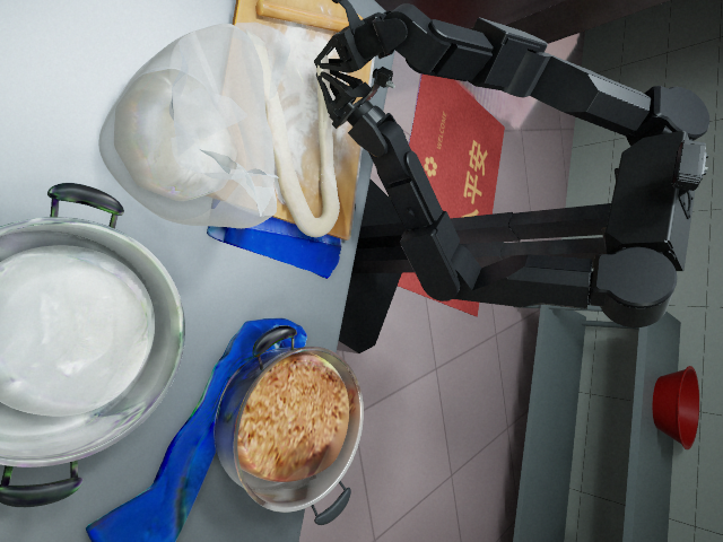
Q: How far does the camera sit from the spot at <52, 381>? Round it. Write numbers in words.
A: sixty-two centimetres
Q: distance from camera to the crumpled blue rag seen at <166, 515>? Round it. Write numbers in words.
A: seventy-eight centimetres
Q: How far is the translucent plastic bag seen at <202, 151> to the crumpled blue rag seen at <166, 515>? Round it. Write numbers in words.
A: fifty-seven centimetres
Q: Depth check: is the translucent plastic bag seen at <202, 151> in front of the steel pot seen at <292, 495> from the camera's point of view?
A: yep
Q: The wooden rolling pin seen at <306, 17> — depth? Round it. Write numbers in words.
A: ninety-six centimetres
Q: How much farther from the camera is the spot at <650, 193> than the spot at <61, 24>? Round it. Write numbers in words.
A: twenty-five centimetres
